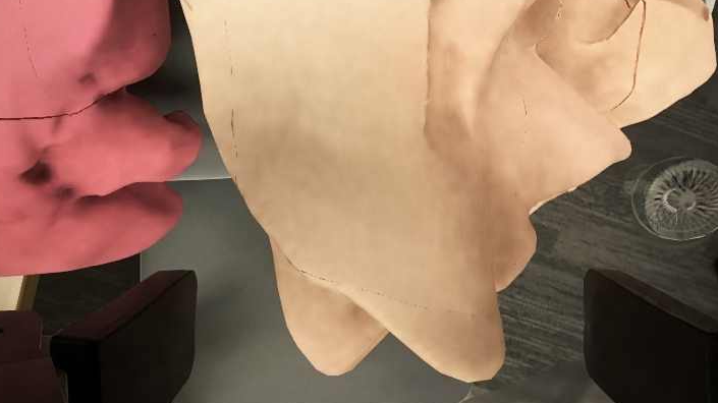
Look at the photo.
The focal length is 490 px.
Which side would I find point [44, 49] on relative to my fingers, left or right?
left

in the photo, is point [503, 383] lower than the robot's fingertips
Yes

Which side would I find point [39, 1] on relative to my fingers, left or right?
left

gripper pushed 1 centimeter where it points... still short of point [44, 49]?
Yes

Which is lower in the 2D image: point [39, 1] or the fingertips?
The fingertips

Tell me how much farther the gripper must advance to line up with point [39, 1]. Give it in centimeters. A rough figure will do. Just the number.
2

